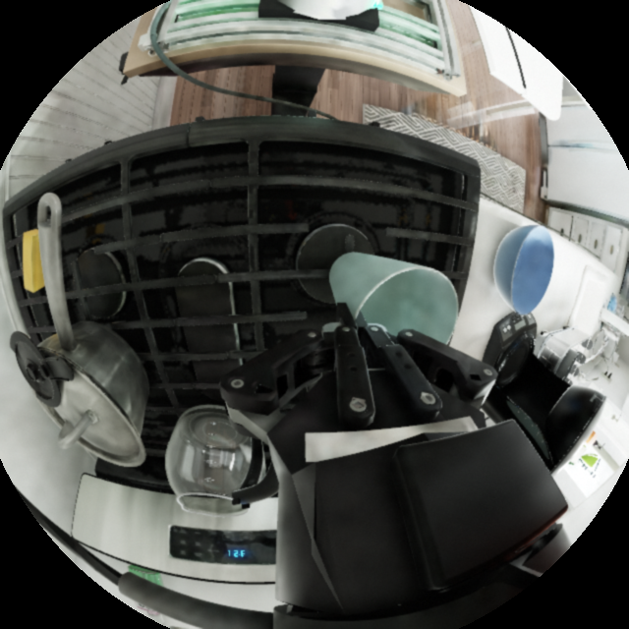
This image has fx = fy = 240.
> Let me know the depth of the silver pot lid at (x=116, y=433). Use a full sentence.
The camera sees the silver pot lid at (x=116, y=433) at a depth of 0.181 meters.
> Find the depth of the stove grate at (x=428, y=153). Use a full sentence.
The camera sees the stove grate at (x=428, y=153) at a depth of 0.219 meters.
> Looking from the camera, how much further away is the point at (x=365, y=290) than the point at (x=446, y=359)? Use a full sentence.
From the viewpoint, the point at (x=365, y=290) is farther than the point at (x=446, y=359) by approximately 0.040 meters.
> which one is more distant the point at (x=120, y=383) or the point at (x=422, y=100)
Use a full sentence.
Looking at the point at (x=120, y=383) and the point at (x=422, y=100), the one further back is the point at (x=422, y=100).
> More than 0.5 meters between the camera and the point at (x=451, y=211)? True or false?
False.
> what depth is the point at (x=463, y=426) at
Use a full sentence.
The distance from the camera to the point at (x=463, y=426) is 0.065 meters.
